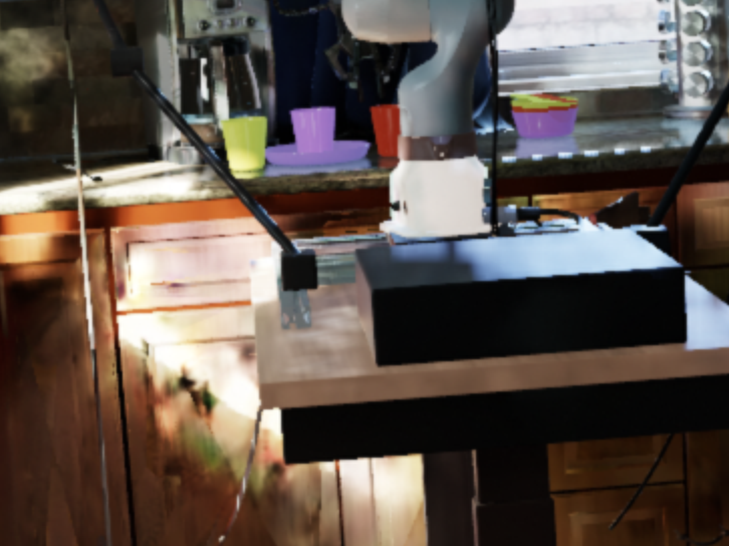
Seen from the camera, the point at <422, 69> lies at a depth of 11 ft.
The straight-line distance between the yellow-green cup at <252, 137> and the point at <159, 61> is 1 ft.
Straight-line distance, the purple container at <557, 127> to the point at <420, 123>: 2 ft.
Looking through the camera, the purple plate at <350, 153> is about 13 ft away.
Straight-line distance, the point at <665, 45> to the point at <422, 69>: 3 ft.
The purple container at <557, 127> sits 13 ft from the camera.
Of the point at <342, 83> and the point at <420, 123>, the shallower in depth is the point at <420, 123>.
